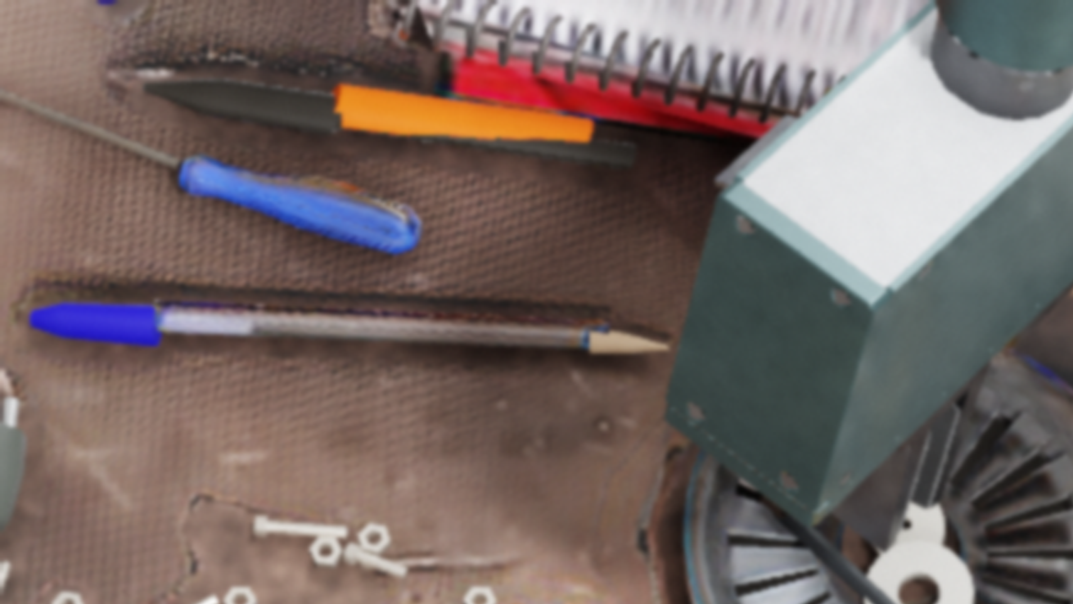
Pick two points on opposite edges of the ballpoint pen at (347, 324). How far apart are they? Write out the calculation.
True size ≈ 11.9 cm
Edges: (154, 316), (640, 338)
Apparent size = sqrt((640 - 154)^2 + (338 - 316)^2) = 486 px
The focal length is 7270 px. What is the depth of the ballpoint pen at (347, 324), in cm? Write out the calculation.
Distance from the camera = focal length * true size / apparent size = 7270 * 11.9 / 486 = 178.0 cm
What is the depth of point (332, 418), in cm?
177.2
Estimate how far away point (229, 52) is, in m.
1.812
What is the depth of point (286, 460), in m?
1.767
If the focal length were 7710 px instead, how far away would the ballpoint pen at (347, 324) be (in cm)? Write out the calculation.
Distance from the camera = focal length * true size / apparent size = 7710 * 11.9 / 486 = 188.8 cm
